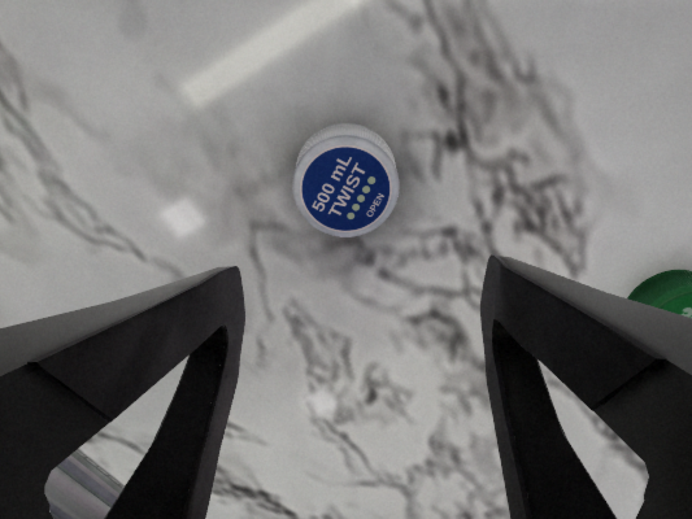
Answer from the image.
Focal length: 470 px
<question>Tell me the distance from the viewpoint to the spot at pixel (270, 235).</question>
<answer>15.3 cm</answer>
<question>Tell me: the spot at pixel (617, 72) or the spot at pixel (297, 469), which is nearer the camera?</question>
<answer>The spot at pixel (617, 72)</answer>
<question>I'd like to know which is nearer the camera: the spot at pixel (168, 179) or the spot at pixel (125, 322).</question>
<answer>The spot at pixel (125, 322)</answer>
<question>At what distance from the camera does the spot at pixel (11, 203) appear?</question>
<answer>14.8 cm</answer>
